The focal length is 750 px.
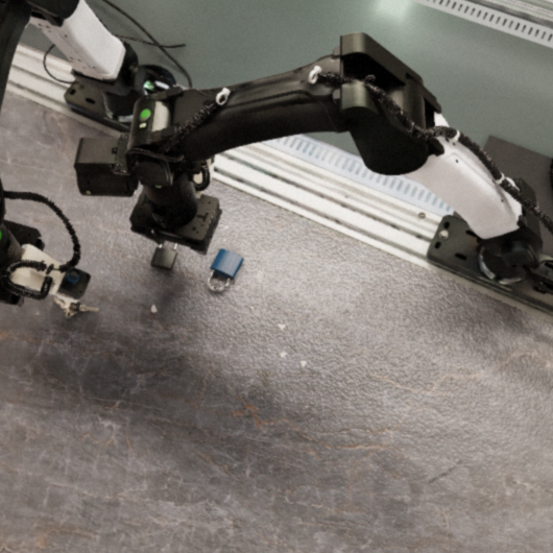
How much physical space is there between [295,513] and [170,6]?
85.6 cm

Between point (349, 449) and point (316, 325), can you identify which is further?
point (316, 325)

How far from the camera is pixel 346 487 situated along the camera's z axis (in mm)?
943

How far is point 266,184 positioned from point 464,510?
0.528 metres

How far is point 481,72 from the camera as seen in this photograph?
1.217 m

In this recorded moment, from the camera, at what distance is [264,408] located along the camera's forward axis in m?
0.985

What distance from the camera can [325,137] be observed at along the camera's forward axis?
116.0 centimetres

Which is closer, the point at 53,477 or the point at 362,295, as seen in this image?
the point at 53,477

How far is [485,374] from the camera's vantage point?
101.0 centimetres

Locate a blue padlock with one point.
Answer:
(224, 264)

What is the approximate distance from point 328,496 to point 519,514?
0.230 m

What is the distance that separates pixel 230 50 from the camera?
1235 mm

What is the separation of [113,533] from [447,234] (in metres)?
0.593

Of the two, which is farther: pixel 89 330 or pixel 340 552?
pixel 89 330

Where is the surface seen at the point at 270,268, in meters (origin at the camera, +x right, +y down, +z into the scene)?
(-0.009, -0.011, 1.074)

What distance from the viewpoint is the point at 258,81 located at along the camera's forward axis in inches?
29.67

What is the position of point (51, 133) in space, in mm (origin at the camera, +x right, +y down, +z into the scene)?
(-358, -228, 1173)

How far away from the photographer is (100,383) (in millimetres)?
996
